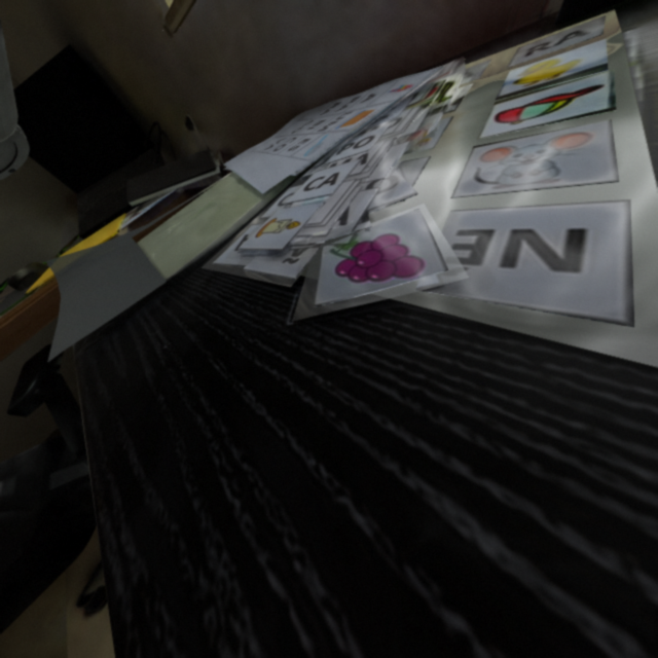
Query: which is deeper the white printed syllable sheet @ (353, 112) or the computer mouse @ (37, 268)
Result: computer mouse
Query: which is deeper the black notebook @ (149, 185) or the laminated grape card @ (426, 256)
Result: black notebook
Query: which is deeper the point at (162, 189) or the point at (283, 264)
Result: point at (162, 189)
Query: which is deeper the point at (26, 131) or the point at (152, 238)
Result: point at (26, 131)
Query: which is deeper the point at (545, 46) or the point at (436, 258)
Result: point at (545, 46)
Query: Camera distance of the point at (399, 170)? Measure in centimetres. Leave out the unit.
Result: 12.8
